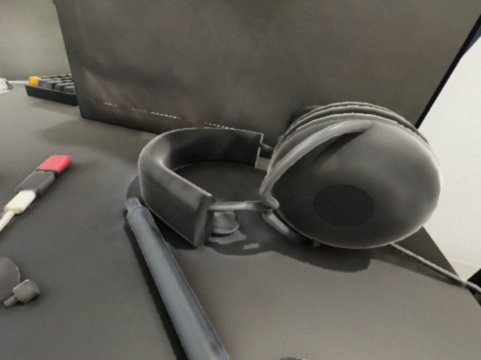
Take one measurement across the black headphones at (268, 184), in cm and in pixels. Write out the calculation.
Physical size ~ 17.7 cm
Edge pixels: (144, 200), (441, 164)
Size in pixels = sqrt((441 - 144)**2 + (200 - 164)**2) = 299 px
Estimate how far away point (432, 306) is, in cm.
13.8
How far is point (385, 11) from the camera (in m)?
0.198
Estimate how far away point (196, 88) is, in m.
0.277
